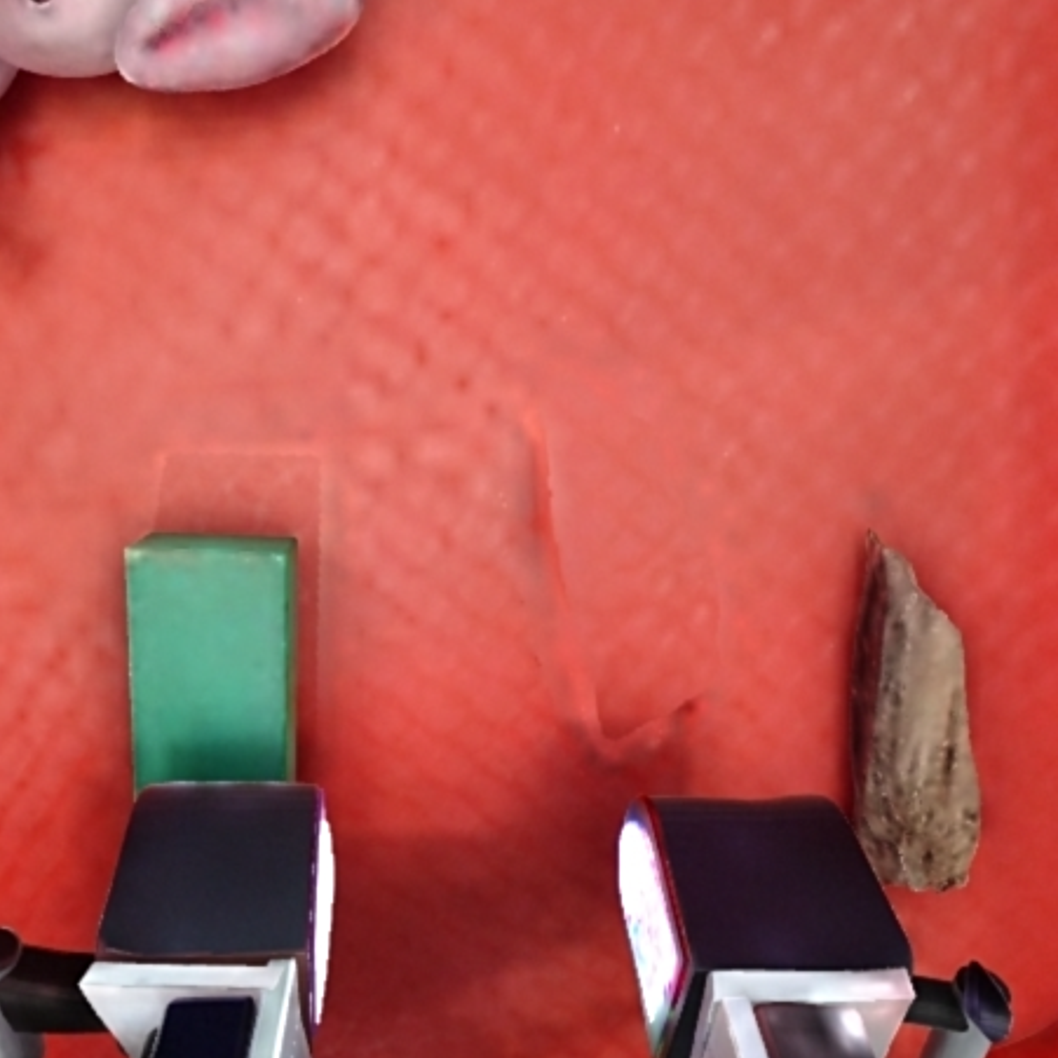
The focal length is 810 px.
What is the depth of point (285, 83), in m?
0.139
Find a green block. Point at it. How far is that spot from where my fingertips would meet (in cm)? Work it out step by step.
Where the fingertips would meet: at (474, 810), depth ≈ 13.3 cm
Green block: at (193, 683), depth ≈ 14.8 cm
Forward = object depth − fingertip depth = 14.8 − 13.3 = 1.5 cm
Right of the fingertips ≈ -5.0 cm
Down from the fingertips ≈ -1.8 cm
Total distance = √(forward² + right² + down²) = √(1.5² + (-5.0)² + (-1.8)²) = 5.5 cm
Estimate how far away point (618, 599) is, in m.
0.160
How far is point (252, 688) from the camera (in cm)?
14.8
